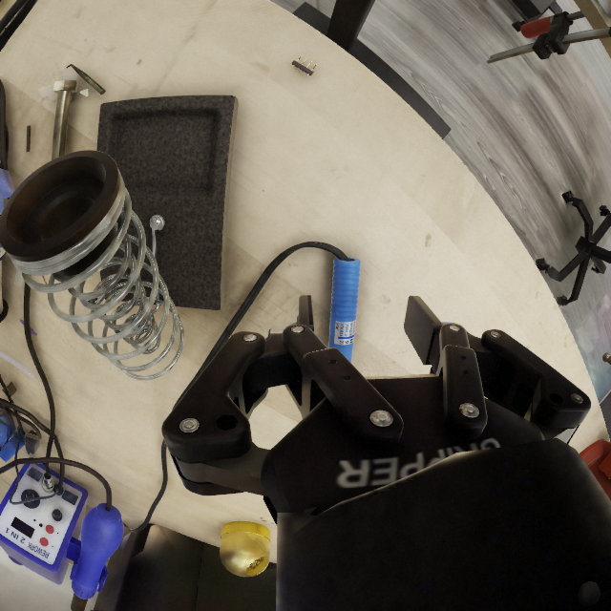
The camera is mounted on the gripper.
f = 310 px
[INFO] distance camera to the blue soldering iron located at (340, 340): 20 cm.
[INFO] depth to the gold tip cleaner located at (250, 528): 31 cm.
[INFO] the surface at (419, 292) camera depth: 21 cm.
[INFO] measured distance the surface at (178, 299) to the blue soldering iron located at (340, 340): 10 cm.
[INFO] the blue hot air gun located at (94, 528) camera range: 22 cm.
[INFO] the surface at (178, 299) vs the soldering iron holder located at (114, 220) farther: The surface at (178, 299).
